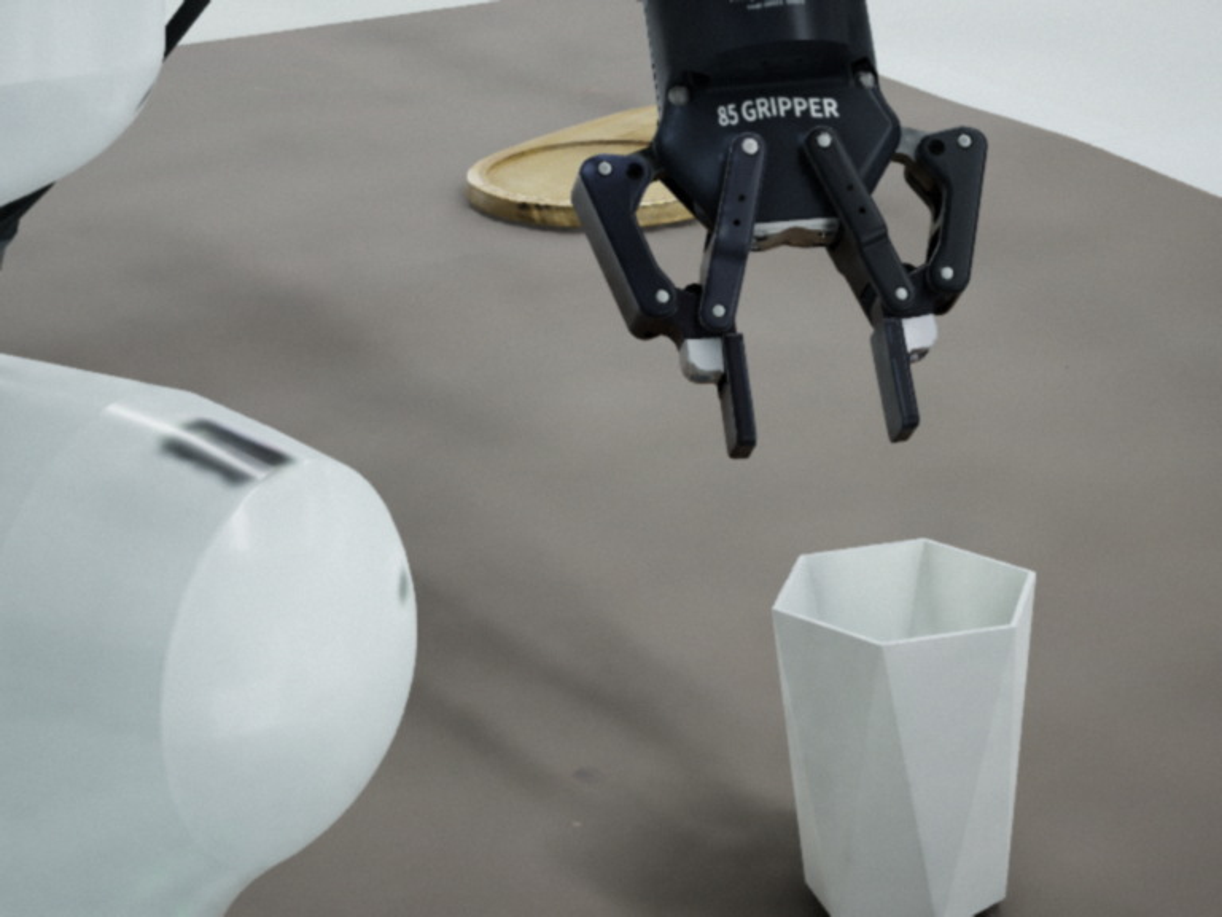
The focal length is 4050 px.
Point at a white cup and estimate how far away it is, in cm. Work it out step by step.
Position in the image: (920, 811)
Opposite edges: (786, 727), (1021, 727)
Size in pixels = 1021 − 786 = 235 px
Physical size ≈ 7.3 cm
Depth = focal length × physical size ÷ size in pixels = 4050 × 7.3 ÷ 235 = 125.8 cm
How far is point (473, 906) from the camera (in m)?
1.299
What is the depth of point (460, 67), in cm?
228.7
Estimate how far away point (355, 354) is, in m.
1.814
